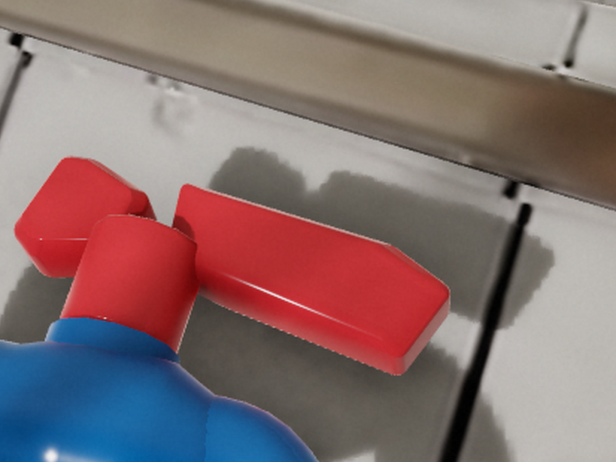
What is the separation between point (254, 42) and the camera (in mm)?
201

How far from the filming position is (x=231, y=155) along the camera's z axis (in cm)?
19.7

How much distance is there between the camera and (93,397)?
13.2 cm

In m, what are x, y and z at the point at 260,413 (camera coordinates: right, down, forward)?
(-0.005, 0.021, 0.138)

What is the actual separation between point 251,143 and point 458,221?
0.118ft

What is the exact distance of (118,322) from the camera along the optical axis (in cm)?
14.2

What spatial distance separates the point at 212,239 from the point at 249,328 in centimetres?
4.0

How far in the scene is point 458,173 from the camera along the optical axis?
0.191 metres

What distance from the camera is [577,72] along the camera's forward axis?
193 mm

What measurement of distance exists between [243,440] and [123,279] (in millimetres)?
25

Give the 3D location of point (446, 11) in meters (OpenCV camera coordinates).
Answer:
(0.022, -0.035, 0.200)

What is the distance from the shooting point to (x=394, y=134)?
19.2 cm

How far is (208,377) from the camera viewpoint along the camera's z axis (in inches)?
7.33

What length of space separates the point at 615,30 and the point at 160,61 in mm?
73

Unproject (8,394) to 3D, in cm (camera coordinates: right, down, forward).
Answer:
(-3.3, 1.8, 13.4)

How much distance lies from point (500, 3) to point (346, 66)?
0.027 metres

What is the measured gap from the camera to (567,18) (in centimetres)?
19.6
